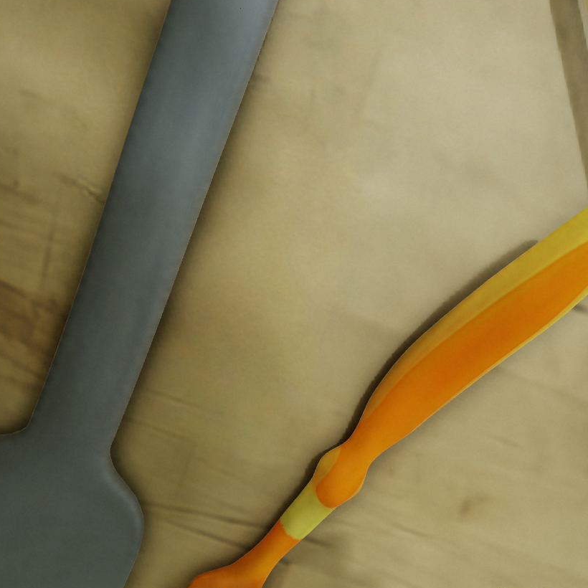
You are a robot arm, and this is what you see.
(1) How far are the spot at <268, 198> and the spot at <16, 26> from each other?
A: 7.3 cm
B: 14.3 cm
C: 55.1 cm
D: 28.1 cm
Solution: A
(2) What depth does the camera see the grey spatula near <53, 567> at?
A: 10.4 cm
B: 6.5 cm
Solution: A
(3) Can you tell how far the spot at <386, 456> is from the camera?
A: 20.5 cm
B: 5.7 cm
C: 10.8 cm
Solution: C
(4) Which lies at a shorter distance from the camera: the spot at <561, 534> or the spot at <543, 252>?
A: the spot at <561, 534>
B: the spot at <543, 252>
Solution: B
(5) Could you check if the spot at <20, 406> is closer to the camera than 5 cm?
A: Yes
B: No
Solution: B
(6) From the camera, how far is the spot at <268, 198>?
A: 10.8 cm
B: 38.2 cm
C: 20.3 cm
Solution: A
